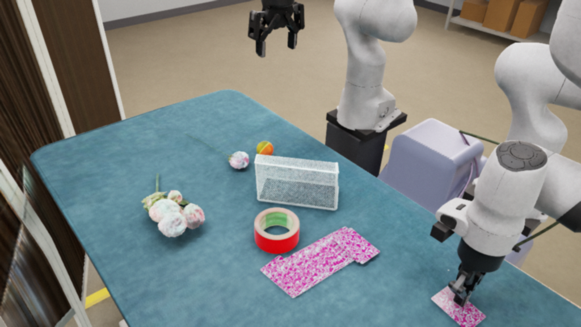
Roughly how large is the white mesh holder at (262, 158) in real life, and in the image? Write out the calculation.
Physical span ≈ 19.7 cm
Edges: (255, 178), (338, 186)
Span in the image = √((338 - 255)² + (186 - 178)²) = 83 px
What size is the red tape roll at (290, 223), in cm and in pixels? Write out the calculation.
Physical span ≈ 10.9 cm
Edges: (276, 207), (276, 253)
Span in the image = 253 - 207 = 46 px
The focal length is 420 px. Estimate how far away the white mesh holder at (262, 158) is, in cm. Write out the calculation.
Depth = focal length × physical span / span in the image = 420 × 19.7 / 83 = 99.7 cm
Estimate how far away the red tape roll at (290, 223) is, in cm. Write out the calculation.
Depth = focal length × physical span / span in the image = 420 × 10.9 / 46 = 99.5 cm
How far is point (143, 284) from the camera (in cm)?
83.5
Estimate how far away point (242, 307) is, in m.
0.799
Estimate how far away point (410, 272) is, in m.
0.876
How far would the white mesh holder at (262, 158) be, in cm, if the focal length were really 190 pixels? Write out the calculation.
Depth = focal length × physical span / span in the image = 190 × 19.7 / 83 = 45.1 cm
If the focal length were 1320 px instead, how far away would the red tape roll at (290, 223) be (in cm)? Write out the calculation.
Depth = focal length × physical span / span in the image = 1320 × 10.9 / 46 = 312.8 cm
